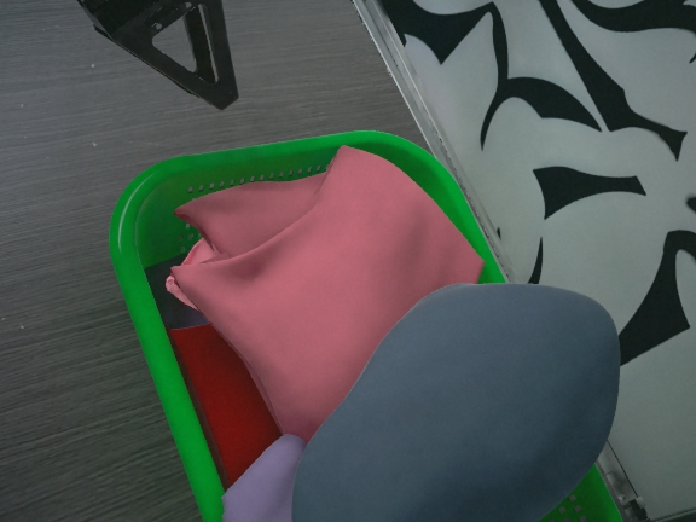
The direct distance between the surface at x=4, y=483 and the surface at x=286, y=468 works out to 18 centimetres.
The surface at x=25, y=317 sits 59 centimetres from the camera.
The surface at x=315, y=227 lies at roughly 55 centimetres from the camera.
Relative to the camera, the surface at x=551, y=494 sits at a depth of 52 centimetres.
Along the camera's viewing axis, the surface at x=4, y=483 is 54 centimetres out.
